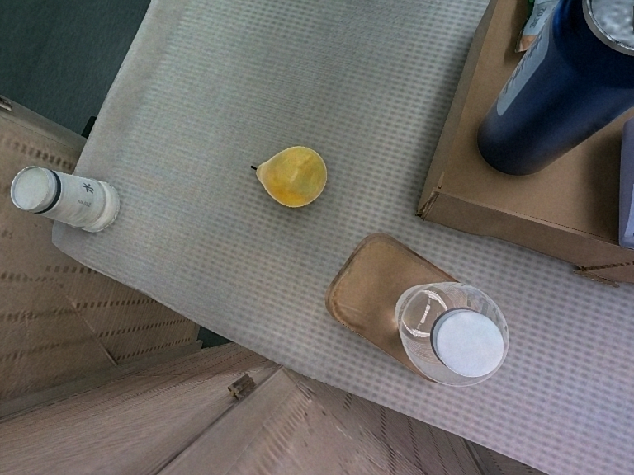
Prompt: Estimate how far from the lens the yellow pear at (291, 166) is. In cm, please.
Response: about 38.7 centimeters

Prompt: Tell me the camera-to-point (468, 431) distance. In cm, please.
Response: about 38.5 centimeters

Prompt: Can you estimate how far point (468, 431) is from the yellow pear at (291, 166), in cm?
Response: about 35.3 centimeters

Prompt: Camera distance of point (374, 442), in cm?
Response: about 44.9 centimeters

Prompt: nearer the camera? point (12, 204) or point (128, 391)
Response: point (12, 204)

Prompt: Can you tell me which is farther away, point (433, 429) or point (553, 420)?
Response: point (433, 429)

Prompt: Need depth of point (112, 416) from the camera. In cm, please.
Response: about 38.7 centimeters

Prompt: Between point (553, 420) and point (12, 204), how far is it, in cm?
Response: about 74.9 centimeters

